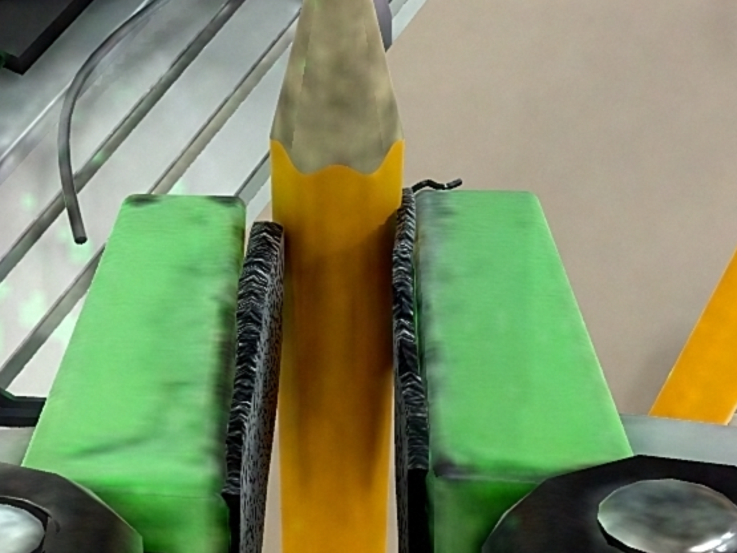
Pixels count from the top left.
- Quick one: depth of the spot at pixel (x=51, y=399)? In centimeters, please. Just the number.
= 6.8
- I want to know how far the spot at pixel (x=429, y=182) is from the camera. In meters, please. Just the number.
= 0.096
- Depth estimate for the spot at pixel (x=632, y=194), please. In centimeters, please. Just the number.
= 33.6
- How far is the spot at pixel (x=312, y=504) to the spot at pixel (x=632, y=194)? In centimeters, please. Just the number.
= 24.0
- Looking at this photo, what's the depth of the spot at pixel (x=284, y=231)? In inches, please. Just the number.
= 3.6
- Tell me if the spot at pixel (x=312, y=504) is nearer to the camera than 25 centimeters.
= yes
